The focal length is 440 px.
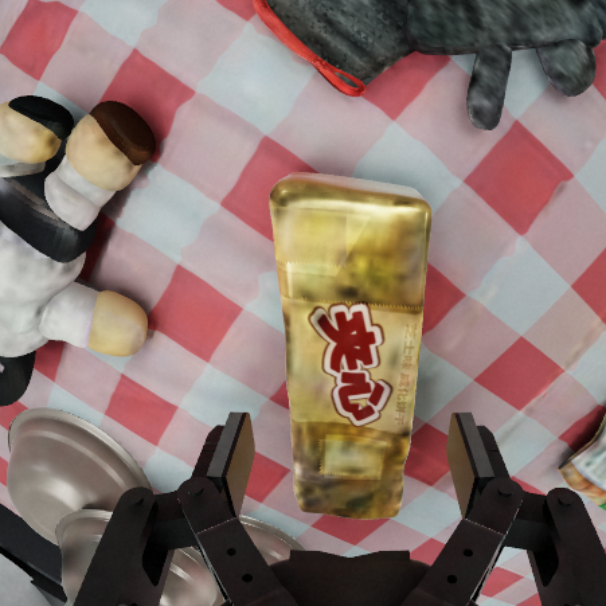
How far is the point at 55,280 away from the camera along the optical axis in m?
0.18

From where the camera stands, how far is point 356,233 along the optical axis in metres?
0.16

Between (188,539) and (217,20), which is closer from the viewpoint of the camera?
(188,539)

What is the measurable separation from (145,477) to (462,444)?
231 millimetres

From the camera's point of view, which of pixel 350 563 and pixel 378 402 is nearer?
pixel 350 563

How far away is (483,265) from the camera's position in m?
0.20

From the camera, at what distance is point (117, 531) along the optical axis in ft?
0.34

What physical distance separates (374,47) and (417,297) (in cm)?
10.4

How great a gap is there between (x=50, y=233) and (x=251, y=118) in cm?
10.0

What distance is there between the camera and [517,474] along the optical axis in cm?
24.9

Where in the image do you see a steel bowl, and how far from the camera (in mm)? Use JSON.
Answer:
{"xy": [62, 470], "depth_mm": 242}

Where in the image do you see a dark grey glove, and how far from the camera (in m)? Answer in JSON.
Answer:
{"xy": [376, 11], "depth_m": 0.150}

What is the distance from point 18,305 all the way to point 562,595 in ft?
0.76

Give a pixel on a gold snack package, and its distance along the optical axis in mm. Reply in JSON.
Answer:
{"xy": [374, 235], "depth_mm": 156}

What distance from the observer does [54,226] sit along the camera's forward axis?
167 millimetres

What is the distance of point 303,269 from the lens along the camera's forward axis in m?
0.16

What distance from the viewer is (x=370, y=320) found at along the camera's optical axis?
0.17 m

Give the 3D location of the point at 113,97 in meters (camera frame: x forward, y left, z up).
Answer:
(0.187, 0.093, 0.101)

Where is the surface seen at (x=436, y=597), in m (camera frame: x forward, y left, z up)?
(0.077, -0.028, -0.063)

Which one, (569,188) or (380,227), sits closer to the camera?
(380,227)
